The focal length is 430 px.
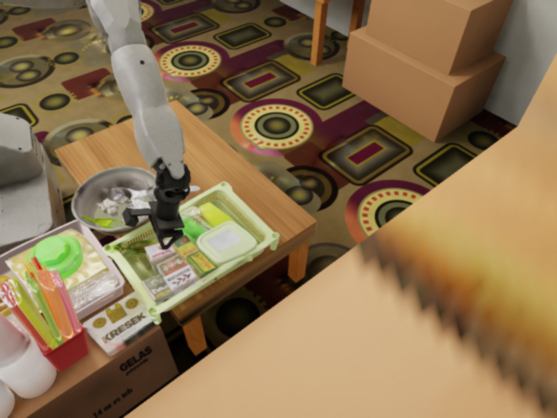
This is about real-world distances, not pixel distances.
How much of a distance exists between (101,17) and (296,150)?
3.845 feet

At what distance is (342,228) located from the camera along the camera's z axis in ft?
5.713

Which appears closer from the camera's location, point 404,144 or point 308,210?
point 308,210

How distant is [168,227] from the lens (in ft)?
3.529

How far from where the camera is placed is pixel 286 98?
234.1 cm

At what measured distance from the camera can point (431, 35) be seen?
1.906 meters

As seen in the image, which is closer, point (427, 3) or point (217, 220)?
point (217, 220)

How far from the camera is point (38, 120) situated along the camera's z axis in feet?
7.092

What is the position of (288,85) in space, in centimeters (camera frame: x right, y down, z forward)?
(5.5, -69.0, 242.6)

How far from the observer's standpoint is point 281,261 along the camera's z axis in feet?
5.344

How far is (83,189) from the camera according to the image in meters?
1.318

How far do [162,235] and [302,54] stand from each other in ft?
6.288

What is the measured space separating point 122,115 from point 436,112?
5.039ft

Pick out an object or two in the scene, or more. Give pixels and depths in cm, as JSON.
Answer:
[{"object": "light green basket", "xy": [143, 271], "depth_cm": 121.3}, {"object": "yellow-green block", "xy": [212, 216], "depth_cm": 129.8}, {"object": "pale green food container", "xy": [230, 237], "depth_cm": 122.6}, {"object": "white packet", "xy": [125, 325], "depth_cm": 109.5}, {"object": "plastic bags", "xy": [82, 299], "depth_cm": 111.6}]

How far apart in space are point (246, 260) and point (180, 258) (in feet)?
0.583

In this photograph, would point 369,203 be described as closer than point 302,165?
Yes

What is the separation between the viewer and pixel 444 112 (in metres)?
1.983

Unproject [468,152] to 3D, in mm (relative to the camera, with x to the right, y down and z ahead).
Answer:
(907, -272, 2077)
